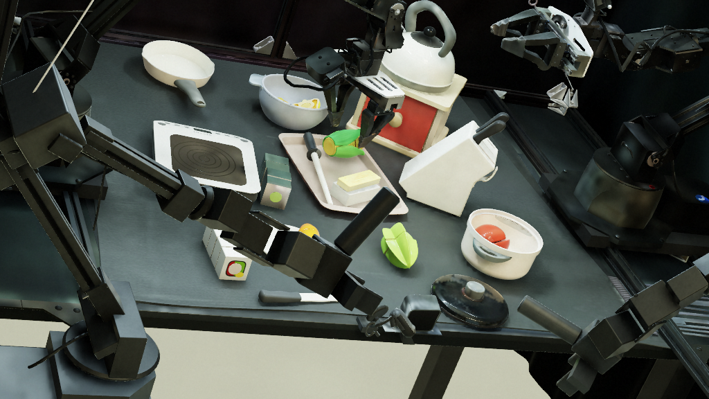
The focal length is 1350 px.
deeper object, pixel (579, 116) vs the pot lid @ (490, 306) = Pixel (579, 116).
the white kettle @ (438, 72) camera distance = 2.2 m.
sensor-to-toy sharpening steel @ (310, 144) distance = 2.1 m.
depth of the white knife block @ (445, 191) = 2.1 m.
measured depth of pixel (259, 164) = 2.0 m.
